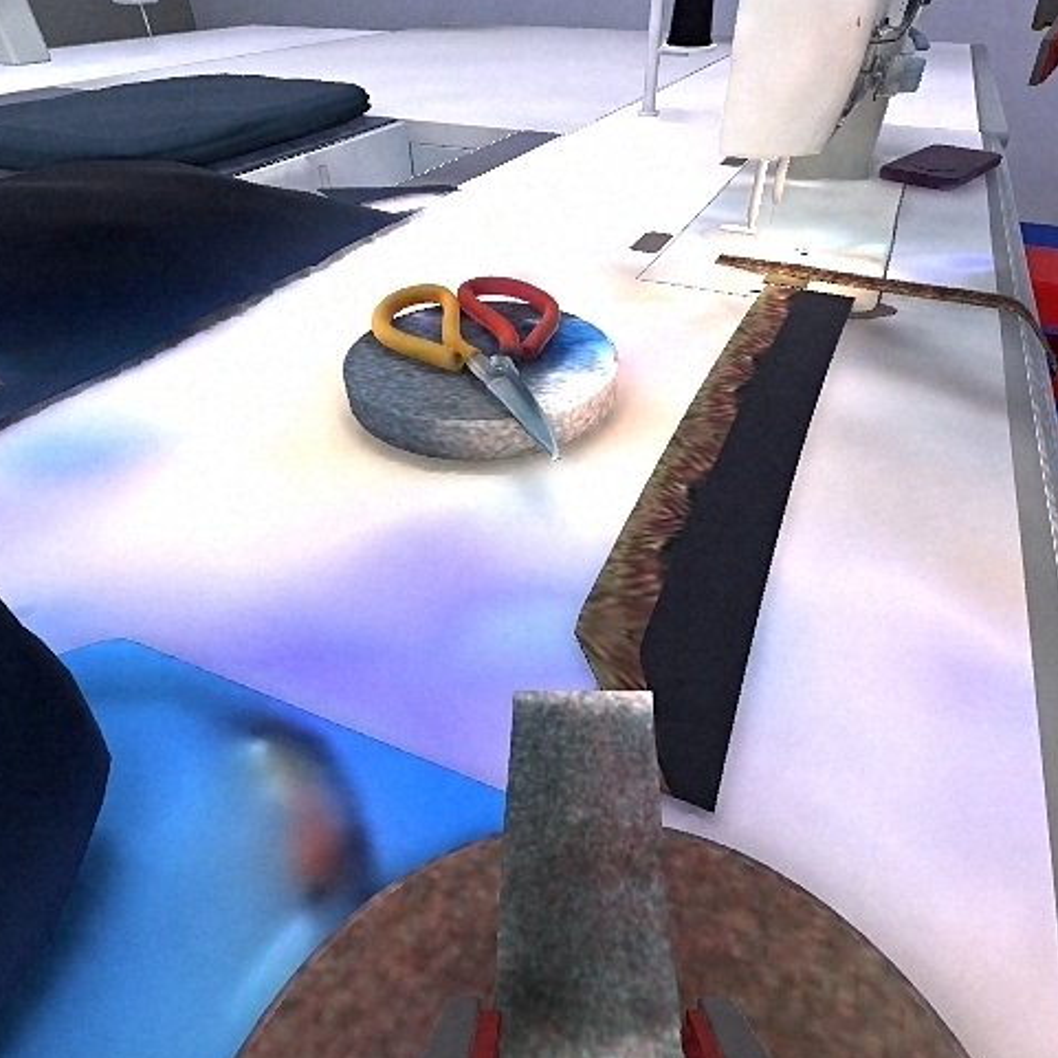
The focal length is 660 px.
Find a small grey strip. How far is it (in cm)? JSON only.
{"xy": [608, 1030], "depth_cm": 9.2}
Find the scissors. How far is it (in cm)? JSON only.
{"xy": [502, 386], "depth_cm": 32.3}
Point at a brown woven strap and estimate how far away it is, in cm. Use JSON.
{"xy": [742, 260], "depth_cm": 52.7}
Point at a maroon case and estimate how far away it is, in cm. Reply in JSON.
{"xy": [955, 161], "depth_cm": 72.5}
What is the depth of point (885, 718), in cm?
22.0
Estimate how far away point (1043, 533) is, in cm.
29.1
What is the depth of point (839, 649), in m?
0.241
